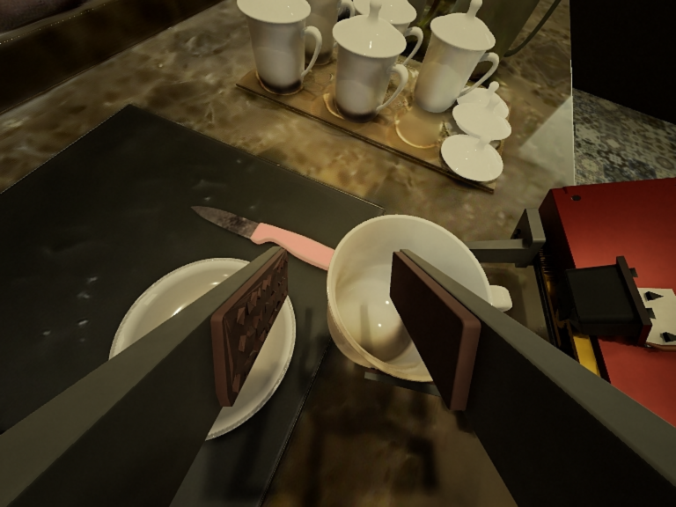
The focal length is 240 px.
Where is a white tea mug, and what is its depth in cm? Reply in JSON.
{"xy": [364, 91], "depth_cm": 33.1}
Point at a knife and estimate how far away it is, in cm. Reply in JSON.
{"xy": [290, 240], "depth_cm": 26.5}
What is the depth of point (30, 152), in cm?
29.6
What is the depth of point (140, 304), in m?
0.209
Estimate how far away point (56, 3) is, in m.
0.336
